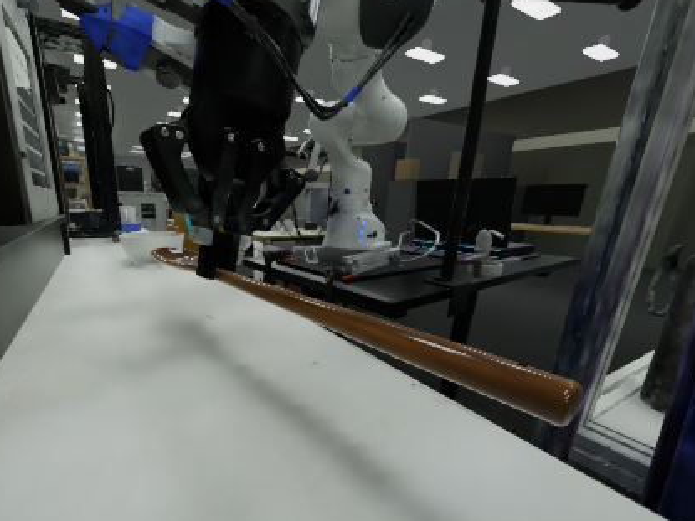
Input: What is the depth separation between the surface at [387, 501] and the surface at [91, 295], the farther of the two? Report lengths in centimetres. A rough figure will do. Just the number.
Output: 22
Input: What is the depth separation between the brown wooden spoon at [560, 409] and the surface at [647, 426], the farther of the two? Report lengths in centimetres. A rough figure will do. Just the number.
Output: 36
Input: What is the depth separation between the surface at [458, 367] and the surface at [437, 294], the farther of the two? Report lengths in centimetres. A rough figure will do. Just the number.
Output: 72
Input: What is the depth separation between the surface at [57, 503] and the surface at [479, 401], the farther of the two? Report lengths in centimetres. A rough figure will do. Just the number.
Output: 178
